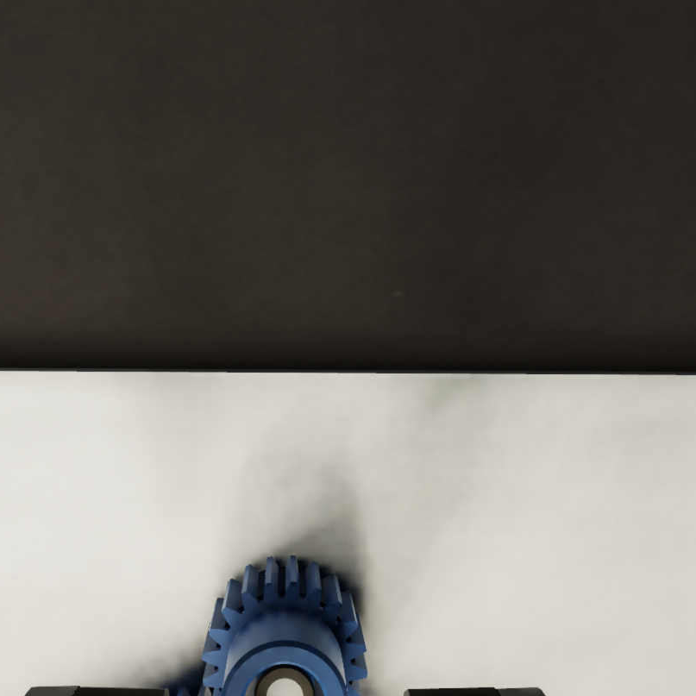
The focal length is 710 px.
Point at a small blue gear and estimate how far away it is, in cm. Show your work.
Position in the image: (332, 639)
Opposite edges: (206, 666), (364, 660)
Size in pixels = sqrt((364 - 206)^2 + (666 - 660)^2) = 158 px
Real size ≈ 2.2 cm
Distance from the camera = focal length * real size / size in pixels = 710 * 2.2 / 158 = 9.9 cm
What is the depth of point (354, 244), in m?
0.115
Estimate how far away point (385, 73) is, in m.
0.116
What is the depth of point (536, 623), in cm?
10.7
